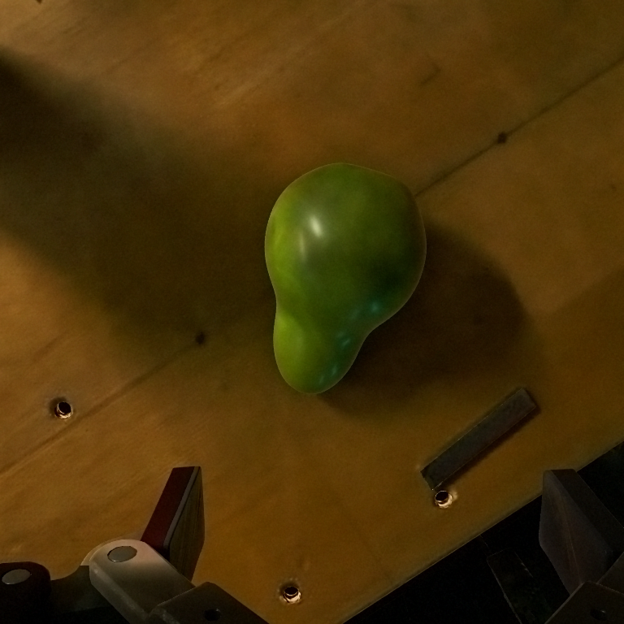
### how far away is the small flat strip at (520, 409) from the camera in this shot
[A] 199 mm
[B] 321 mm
B

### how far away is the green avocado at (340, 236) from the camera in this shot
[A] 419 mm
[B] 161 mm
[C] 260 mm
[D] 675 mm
C

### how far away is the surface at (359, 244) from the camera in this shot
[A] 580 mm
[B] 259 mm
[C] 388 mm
B

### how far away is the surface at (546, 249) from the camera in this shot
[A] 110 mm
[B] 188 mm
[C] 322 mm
C

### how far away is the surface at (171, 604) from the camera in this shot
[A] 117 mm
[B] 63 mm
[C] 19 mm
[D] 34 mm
A

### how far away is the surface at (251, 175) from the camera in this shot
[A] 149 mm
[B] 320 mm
B

